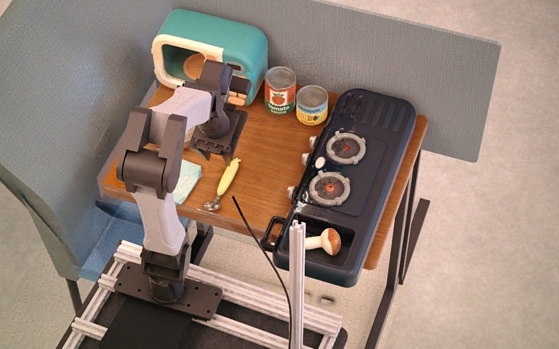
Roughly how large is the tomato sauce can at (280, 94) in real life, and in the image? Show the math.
Physical size ≈ 10.5 cm
Endpoints: (280, 66), (280, 115)
Size in the image = 115 − 66 = 49 px
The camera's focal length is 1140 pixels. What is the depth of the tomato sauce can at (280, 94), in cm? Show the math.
Depth = focal length × physical size ÷ size in the image = 1140 × 10.5 ÷ 49 = 244.3 cm
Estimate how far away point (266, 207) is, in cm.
229.2
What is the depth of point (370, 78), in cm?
242.1
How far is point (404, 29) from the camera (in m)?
2.280
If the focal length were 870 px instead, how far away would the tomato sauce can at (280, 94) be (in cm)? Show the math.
Depth = focal length × physical size ÷ size in the image = 870 × 10.5 ÷ 49 = 186.4 cm
